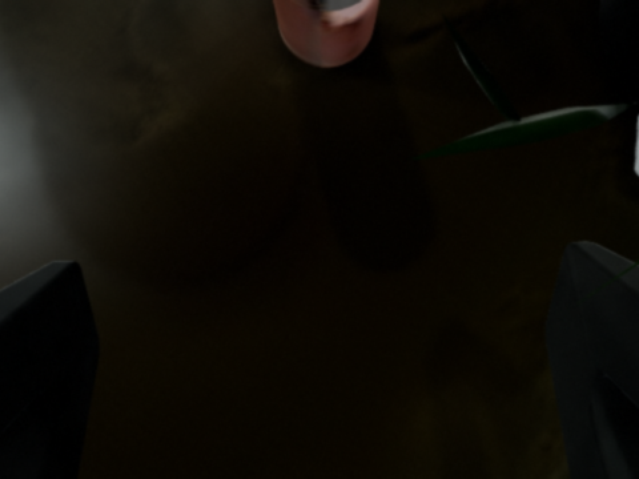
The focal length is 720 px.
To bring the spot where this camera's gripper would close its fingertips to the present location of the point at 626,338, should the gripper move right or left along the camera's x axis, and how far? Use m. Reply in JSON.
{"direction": "right", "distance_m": 0.027}

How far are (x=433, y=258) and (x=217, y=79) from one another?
2.89 inches

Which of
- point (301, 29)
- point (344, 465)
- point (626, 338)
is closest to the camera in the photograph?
point (626, 338)

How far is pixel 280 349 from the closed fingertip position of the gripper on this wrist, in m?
0.105

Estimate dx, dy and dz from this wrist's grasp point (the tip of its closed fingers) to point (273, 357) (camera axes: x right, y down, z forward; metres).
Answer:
(-0.012, 0.024, 0.102)

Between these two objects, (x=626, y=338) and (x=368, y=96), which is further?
(x=368, y=96)

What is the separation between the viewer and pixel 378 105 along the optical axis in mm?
187

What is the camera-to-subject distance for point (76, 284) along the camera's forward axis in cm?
8.0

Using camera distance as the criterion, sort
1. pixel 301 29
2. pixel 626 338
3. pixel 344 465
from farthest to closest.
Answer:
pixel 344 465 → pixel 301 29 → pixel 626 338

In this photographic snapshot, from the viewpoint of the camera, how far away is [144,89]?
18.8 centimetres

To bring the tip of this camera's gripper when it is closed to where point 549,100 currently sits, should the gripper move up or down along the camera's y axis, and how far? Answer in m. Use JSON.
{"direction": "up", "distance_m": 0.043}

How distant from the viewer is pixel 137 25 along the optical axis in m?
0.188

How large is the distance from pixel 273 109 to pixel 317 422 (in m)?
0.082

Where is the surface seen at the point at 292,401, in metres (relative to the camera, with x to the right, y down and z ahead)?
(-0.007, 0.042, 0.186)

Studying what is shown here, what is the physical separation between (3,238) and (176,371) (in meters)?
0.057

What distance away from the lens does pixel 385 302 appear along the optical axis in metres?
0.186

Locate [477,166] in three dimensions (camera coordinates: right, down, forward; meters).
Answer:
(0.041, -0.019, 0.187)

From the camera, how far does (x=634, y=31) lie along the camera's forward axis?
15.9cm

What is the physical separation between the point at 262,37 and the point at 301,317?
0.074 metres

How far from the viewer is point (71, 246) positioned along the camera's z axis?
0.187 m

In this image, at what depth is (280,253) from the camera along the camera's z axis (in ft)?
0.613

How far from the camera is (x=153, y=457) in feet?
0.610

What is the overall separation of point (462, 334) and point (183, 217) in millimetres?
79

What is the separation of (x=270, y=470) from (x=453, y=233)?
0.077m

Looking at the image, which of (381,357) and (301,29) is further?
(381,357)

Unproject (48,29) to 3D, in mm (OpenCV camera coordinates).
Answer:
(-71, -55, 189)
